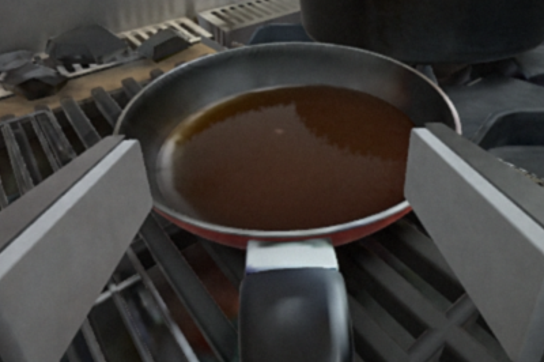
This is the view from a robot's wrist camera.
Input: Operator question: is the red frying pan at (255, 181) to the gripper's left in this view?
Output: Yep
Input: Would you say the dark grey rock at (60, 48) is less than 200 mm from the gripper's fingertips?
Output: Nope
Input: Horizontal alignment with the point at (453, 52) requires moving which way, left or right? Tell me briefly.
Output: Measured against the claw, the point at (453, 52) lies right.
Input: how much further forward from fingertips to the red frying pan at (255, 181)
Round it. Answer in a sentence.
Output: The approach depth from the fingertips to the red frying pan at (255, 181) is about 10 cm.
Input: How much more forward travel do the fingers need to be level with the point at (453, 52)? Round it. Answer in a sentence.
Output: The remaining forward travel before the fingers are even with the point at (453, 52) is 24 cm.
